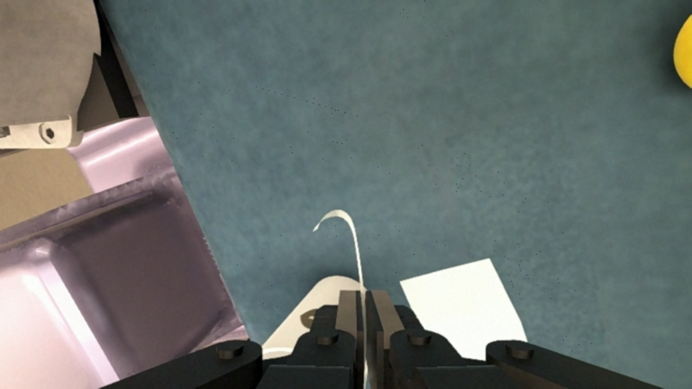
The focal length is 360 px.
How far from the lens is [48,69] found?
0.771 ft

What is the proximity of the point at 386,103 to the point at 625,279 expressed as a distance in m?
0.185

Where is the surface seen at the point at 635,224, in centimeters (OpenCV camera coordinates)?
(17.1, 1.8, 21.0)

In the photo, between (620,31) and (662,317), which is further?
(662,317)

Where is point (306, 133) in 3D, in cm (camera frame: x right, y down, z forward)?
(-2.7, -4.2, 24.6)

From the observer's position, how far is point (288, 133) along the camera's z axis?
249mm

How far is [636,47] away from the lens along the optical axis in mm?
185

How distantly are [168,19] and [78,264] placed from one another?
25.0 centimetres

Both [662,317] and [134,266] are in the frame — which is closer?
[662,317]

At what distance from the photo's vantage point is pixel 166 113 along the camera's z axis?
10.63 inches

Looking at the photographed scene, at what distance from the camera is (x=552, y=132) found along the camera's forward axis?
0.207 meters

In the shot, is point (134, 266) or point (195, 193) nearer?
point (195, 193)

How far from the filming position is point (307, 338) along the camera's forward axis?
7.5 cm

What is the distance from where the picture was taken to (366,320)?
11.3 cm

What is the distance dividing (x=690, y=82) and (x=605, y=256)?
0.347 ft

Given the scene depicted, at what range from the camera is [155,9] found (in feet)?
0.811

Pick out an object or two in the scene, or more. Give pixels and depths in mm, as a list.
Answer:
- thin curved strip (333, 213): 126 mm

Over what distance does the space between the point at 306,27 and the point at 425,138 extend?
10.3 centimetres
